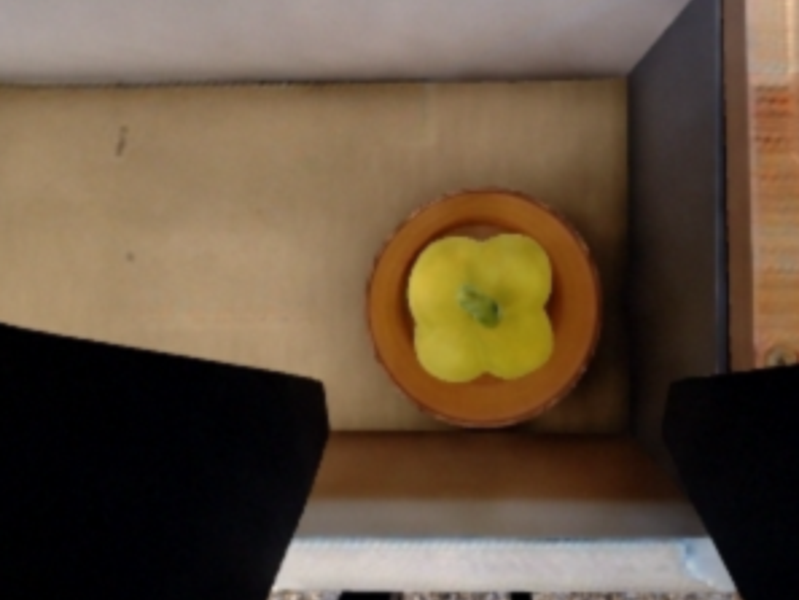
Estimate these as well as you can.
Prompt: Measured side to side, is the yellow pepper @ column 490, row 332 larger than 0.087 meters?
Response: Nope.

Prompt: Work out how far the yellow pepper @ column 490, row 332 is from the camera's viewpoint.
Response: I'd estimate 14.6 centimeters.

